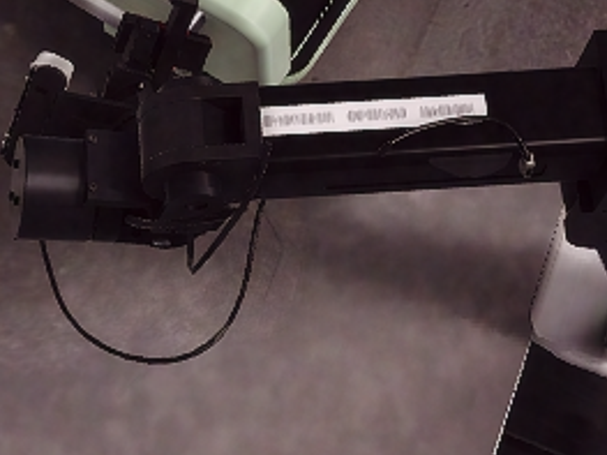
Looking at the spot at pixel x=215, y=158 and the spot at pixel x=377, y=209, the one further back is the spot at pixel x=377, y=209.
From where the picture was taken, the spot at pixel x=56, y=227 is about 32 inches away.
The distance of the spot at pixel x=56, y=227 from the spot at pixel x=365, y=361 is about 17 inches.
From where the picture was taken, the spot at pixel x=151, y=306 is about 47 inches away.
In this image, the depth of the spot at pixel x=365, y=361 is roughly 47 inches.
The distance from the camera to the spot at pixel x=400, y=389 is 46 inches.
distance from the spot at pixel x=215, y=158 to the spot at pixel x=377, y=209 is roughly 19 inches
